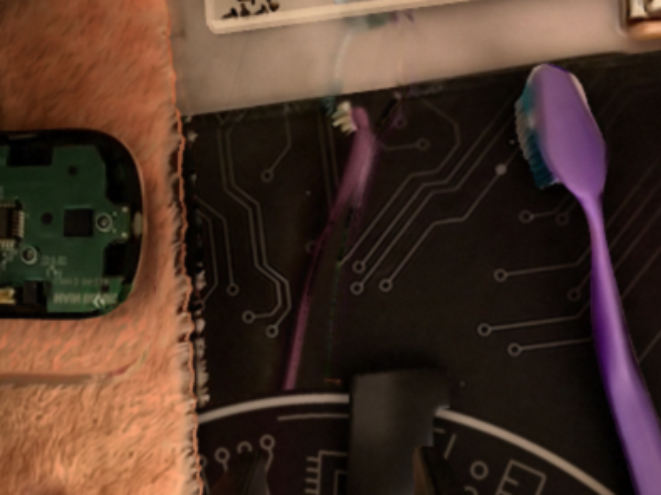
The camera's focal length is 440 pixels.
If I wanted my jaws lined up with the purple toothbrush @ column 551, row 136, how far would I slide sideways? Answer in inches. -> About 2.1in to the right.
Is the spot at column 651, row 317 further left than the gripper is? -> No
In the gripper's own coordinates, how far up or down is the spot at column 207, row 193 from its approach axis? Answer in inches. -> You need 1.7in up.
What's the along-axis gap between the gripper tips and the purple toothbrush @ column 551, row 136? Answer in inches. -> Approximately 1.8in.
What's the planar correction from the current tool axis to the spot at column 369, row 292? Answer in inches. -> Shift 0.3in to the right and 0.7in up.
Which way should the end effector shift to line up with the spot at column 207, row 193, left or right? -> I'd say left.
